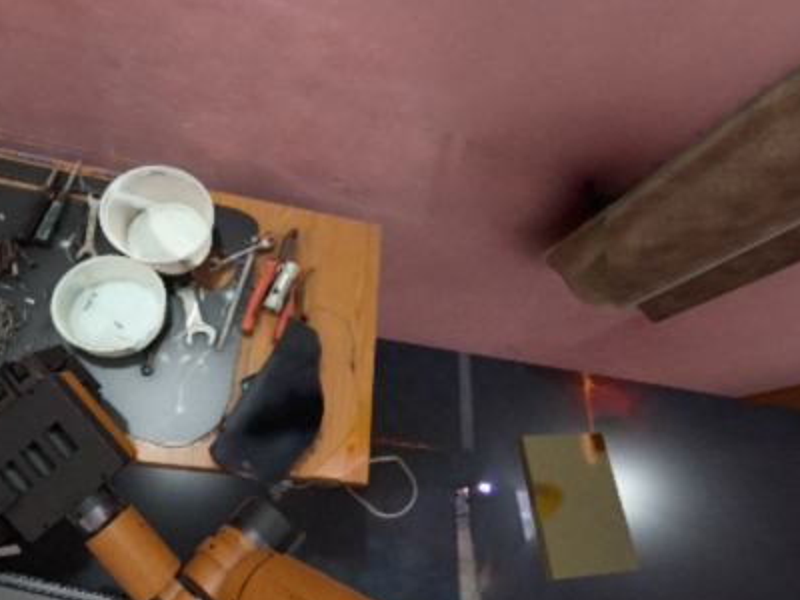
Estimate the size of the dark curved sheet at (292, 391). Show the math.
Real size ≈ 22.0 cm
Edge pixels: (242, 475), (321, 344)
Apparent size = √((321 − 242)² + (475 − 344)²) = 153 px
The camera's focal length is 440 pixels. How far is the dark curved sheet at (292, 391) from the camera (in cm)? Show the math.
Distance = focal length × real size ÷ apparent size = 440 × 22.0 ÷ 153 = 63.3 cm
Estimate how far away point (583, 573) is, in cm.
138.7
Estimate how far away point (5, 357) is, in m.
0.605
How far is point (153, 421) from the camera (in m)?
0.614
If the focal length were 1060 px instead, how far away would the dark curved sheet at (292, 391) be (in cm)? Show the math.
Distance = focal length × real size ÷ apparent size = 1060 × 22.0 ÷ 153 = 152.4 cm
